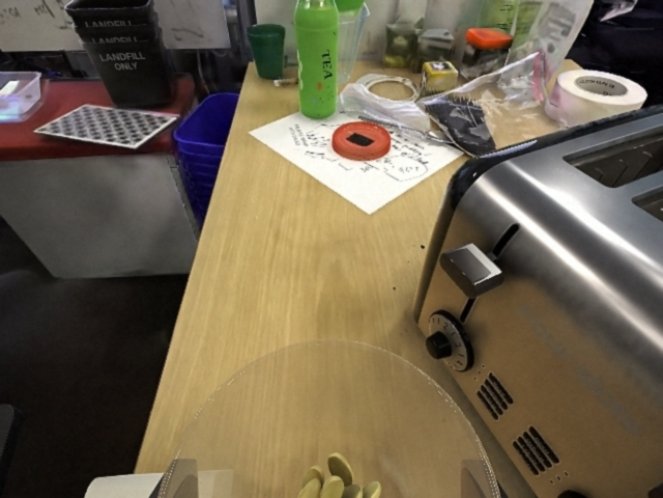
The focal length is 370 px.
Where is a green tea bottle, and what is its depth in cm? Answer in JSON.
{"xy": [309, 23], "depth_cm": 53.9}
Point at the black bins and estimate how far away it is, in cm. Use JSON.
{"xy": [132, 25], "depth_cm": 92.0}
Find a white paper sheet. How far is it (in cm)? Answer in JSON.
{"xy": [305, 138], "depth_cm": 60.7}
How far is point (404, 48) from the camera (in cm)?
78.1
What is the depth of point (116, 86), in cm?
102.1
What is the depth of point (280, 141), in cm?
60.1
